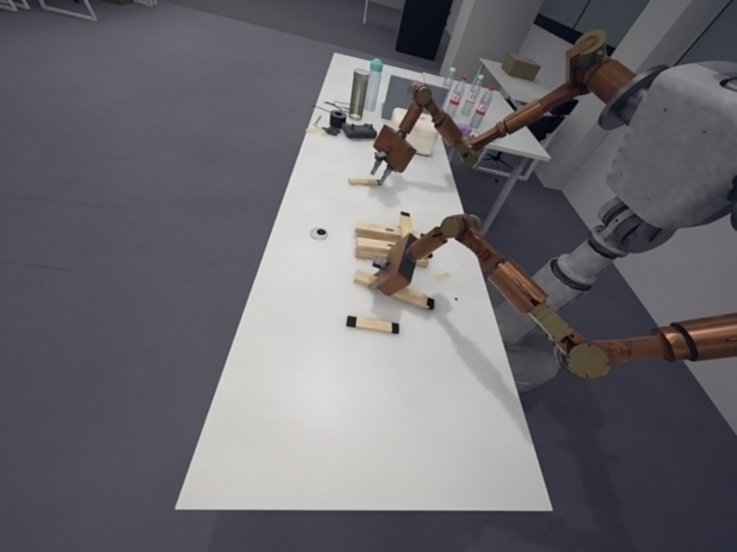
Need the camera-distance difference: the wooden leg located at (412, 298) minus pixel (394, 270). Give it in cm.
roughly 12.5 cm
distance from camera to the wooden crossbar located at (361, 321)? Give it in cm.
roughly 69.8 cm
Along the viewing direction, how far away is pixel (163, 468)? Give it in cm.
roughly 102.2 cm
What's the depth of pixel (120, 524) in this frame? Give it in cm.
roughly 91.6 cm
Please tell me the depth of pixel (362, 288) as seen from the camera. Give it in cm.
roughly 77.8 cm
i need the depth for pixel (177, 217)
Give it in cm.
roughly 179.5 cm
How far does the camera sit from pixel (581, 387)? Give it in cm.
roughly 158.9 cm
